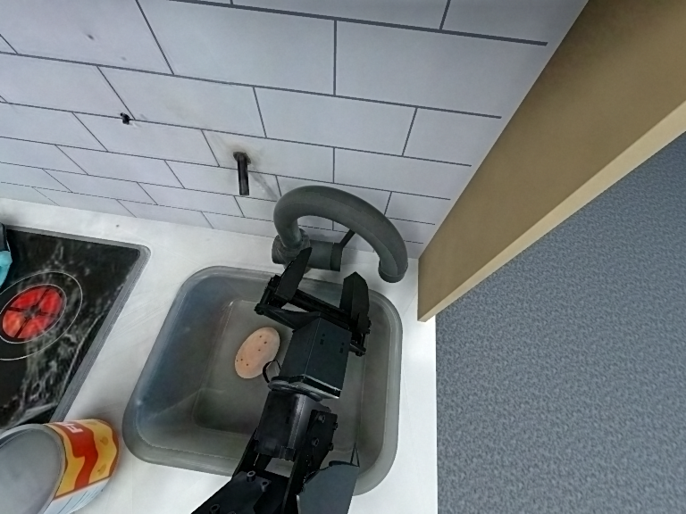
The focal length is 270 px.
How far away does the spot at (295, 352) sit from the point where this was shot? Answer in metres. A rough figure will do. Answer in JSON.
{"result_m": 0.19}
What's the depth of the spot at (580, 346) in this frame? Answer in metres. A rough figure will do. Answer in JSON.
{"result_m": 0.92}
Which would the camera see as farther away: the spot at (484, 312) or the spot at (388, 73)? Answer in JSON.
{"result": "spot at (484, 312)"}
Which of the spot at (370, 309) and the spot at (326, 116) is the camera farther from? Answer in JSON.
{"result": "spot at (370, 309)"}
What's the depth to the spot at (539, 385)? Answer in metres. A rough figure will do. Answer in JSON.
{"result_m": 0.86}
